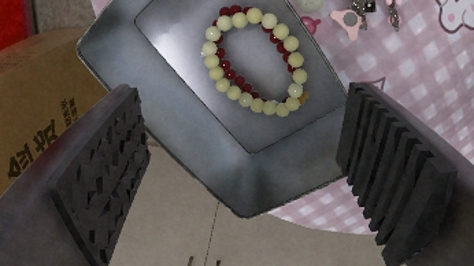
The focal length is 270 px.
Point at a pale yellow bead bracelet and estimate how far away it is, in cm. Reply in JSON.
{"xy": [267, 21], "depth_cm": 14.9}
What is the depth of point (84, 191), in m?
0.037
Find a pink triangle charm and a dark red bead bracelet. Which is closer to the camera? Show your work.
Pink triangle charm: pixel (348, 21), depth ≈ 15.6 cm
Dark red bead bracelet: pixel (241, 80), depth ≈ 17.9 cm
Comparison: 15.6 < 17.9
Closer: pink triangle charm
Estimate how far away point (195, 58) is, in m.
0.183
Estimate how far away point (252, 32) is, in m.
0.171
